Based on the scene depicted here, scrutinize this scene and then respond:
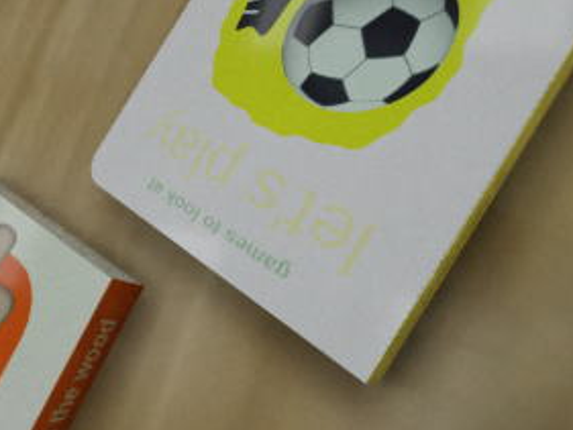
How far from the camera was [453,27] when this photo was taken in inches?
3.76

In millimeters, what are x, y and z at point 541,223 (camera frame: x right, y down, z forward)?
(46, 1, 94)

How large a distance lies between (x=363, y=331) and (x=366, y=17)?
0.066m

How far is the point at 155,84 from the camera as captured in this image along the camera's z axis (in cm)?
12.0

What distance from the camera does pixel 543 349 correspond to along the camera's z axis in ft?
0.292

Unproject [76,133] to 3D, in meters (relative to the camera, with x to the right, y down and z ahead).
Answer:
(-0.072, -0.028, 0.145)

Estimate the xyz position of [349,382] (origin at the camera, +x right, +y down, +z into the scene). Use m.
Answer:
(0.011, 0.034, 0.098)

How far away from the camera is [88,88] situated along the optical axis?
0.149 meters

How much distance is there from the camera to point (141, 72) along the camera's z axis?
14.2cm

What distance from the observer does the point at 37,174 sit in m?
0.147

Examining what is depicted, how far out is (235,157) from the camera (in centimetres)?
10.5

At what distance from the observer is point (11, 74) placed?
168 mm

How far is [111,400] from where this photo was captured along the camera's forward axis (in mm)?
115
